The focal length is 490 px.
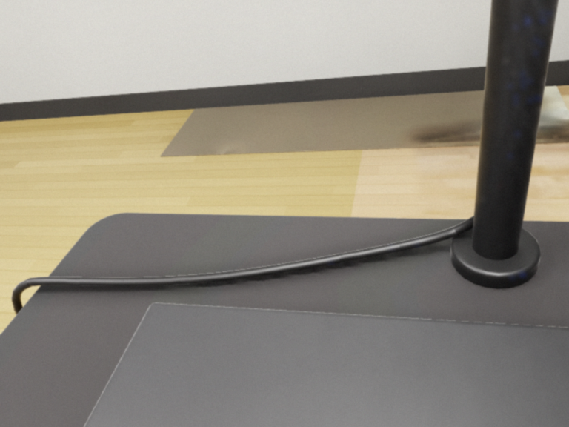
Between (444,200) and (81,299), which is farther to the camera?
(444,200)

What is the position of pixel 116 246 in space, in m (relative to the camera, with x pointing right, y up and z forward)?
(-0.126, -0.025, 0.366)

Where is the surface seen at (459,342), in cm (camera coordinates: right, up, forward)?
(7.7, -5.7, 21.6)

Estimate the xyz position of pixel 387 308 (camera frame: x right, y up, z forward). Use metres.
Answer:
(0.058, -0.053, 0.275)

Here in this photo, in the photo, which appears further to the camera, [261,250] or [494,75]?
[261,250]

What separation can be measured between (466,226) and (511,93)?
93 mm

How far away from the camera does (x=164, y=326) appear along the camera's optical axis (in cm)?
25.4

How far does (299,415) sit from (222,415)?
1.31 inches

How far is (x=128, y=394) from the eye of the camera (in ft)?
0.739

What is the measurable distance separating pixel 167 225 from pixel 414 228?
0.602ft

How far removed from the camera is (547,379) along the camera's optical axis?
19.6 cm

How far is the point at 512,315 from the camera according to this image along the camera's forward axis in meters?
0.257

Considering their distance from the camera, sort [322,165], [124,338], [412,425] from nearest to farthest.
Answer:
[412,425]
[124,338]
[322,165]

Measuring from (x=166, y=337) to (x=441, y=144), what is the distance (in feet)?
5.464

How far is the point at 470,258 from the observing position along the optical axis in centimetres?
27.7

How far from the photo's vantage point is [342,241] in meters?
0.325

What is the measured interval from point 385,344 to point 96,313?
190 mm

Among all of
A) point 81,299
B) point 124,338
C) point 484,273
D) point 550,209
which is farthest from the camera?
point 550,209

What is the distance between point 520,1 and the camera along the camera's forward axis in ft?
0.620

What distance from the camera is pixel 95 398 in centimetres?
26.4

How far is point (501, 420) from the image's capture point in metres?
0.187

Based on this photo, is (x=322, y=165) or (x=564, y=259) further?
(x=322, y=165)

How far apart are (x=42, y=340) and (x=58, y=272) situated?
63 mm
